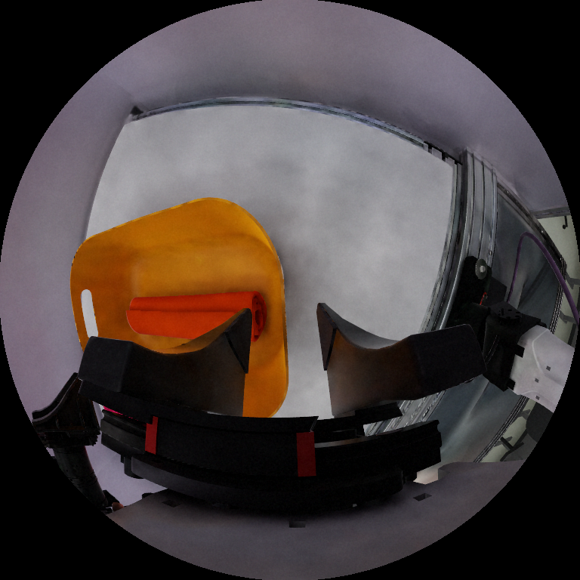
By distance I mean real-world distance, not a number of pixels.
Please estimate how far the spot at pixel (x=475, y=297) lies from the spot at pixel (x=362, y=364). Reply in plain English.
The direct distance between the spot at pixel (x=475, y=297) and the spot at pixel (x=362, y=364) works out to 32.2 cm.
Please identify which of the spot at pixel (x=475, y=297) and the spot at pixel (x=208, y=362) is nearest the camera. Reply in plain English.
Measured from the camera, the closer of the spot at pixel (x=475, y=297) and the spot at pixel (x=208, y=362) is the spot at pixel (x=208, y=362).
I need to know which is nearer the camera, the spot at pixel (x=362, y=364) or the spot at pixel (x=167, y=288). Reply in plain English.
Checking the spot at pixel (x=362, y=364) against the spot at pixel (x=167, y=288), the one with less depth is the spot at pixel (x=362, y=364).
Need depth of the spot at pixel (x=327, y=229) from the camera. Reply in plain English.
The range from the camera to the spot at pixel (x=327, y=229) is 24.8 cm.
